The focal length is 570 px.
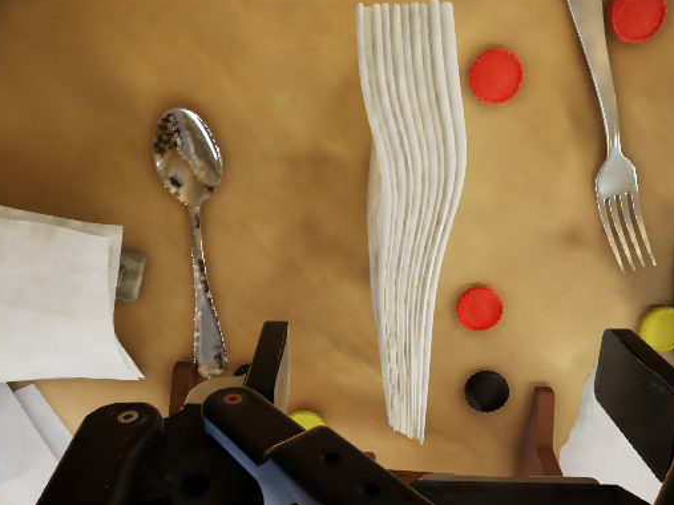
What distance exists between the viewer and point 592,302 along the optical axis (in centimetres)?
38.7

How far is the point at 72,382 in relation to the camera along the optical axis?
414 millimetres

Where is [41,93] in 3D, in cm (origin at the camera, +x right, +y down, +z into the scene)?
(-18.1, -9.8, 35.4)

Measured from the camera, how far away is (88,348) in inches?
13.89

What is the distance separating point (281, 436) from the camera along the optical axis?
98 mm

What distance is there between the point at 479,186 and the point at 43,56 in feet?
0.919

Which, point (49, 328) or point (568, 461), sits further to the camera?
point (568, 461)

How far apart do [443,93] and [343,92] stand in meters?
0.169

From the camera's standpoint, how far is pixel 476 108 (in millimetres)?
350

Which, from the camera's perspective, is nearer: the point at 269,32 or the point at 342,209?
the point at 269,32

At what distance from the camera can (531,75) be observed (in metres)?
0.344

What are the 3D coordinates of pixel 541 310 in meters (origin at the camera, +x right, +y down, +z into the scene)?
(0.142, 0.040, 0.390)

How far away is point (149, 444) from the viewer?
0.099 meters

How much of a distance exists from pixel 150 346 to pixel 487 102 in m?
0.280

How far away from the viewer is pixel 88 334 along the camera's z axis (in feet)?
1.108

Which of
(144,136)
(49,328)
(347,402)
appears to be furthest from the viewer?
(347,402)

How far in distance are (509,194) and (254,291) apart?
0.182 metres
